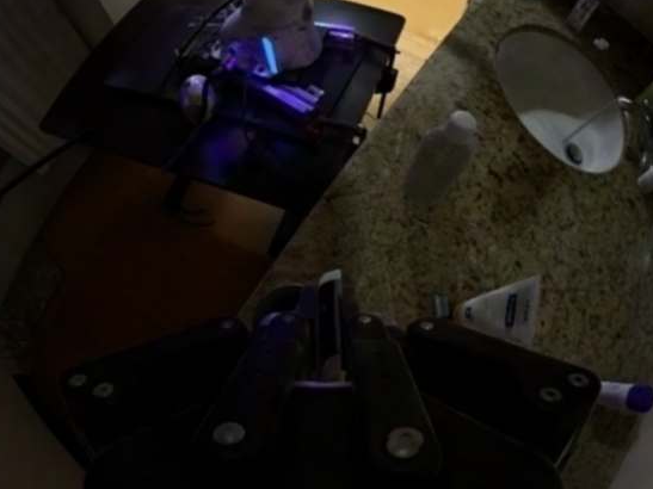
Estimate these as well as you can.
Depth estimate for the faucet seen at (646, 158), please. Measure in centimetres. 43.1
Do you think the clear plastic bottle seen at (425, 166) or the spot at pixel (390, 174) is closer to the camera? clear plastic bottle seen at (425, 166)
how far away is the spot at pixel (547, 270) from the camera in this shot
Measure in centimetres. 40.1
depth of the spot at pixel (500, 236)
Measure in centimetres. 41.5
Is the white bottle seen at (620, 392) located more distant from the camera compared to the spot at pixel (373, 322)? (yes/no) Yes.
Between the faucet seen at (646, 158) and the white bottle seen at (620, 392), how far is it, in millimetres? 482
